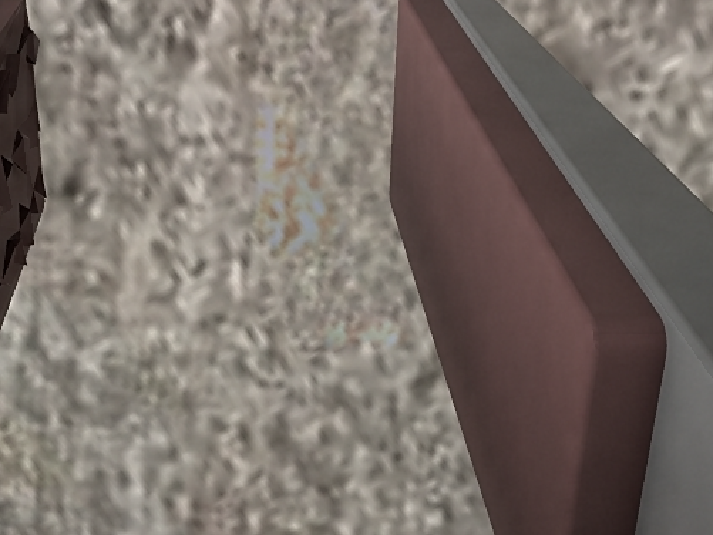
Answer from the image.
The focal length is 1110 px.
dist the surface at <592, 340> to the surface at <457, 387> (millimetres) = 27
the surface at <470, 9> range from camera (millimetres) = 84
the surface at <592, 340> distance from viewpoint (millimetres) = 45
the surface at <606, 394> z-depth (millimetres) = 46
